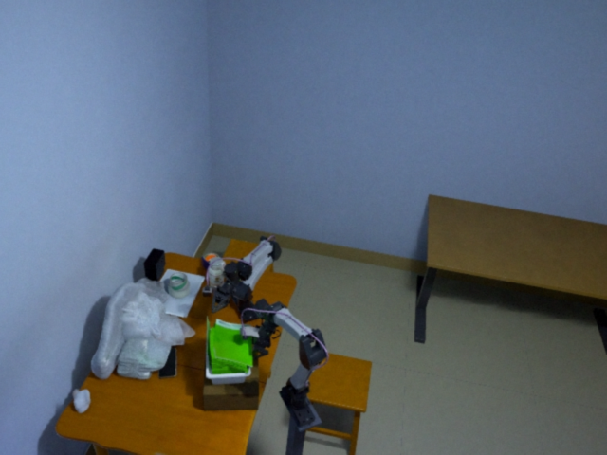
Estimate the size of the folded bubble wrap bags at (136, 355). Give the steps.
True size ≈ 19.5 cm
Endpoints: (121, 351), (164, 365)
Size in the image = √((164 − 121)² + (365 − 351)²) = 45 px
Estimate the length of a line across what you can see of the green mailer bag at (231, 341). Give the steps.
True size ≈ 16.9 cm
Endpoints: (213, 337), (252, 347)
Size in the image = √((252 − 213)² + (347 − 337)²) = 40 px
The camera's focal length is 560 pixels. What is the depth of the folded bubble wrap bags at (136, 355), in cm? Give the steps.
Distance = focal length × true size ÷ size in the image = 560 × 19.5 ÷ 45 = 242.7 cm
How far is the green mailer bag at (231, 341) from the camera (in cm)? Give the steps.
Distance = focal length × true size ÷ size in the image = 560 × 16.9 ÷ 40 = 236.6 cm
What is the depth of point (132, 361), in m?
2.405
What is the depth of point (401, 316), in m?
3.928
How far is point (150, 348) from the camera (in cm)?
245.4
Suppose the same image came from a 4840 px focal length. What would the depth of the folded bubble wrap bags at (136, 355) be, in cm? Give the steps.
Distance = focal length × true size ÷ size in the image = 4840 × 19.5 ÷ 45 = 2097.3 cm
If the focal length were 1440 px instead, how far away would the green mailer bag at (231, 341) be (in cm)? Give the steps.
Distance = focal length × true size ÷ size in the image = 1440 × 16.9 ÷ 40 = 608.4 cm
